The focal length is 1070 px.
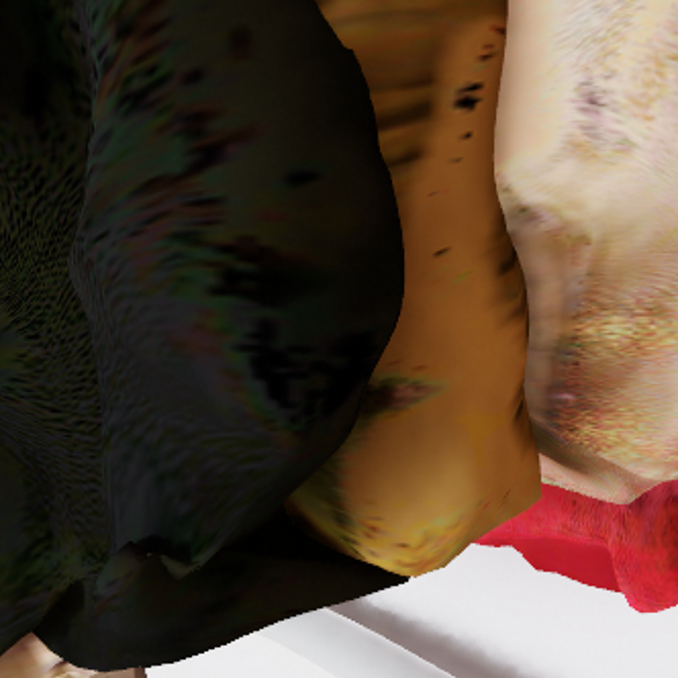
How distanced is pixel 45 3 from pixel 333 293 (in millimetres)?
95

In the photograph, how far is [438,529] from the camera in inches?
8.02

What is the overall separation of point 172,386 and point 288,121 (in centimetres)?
4.7

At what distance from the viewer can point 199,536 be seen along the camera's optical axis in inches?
7.35

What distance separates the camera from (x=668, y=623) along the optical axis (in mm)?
316

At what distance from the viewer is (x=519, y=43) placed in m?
0.187

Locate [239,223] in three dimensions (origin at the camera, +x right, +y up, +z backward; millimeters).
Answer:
(-15, 17, -163)

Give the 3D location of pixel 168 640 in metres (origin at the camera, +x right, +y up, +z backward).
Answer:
(-0.034, -0.061, -0.210)

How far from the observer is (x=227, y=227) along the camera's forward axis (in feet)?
0.537

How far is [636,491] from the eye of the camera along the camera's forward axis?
0.244 m

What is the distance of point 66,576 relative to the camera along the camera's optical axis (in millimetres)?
289

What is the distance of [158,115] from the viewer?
16.3 centimetres

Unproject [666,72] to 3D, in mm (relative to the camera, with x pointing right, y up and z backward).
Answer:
(57, 46, -192)

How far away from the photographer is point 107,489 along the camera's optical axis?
204mm
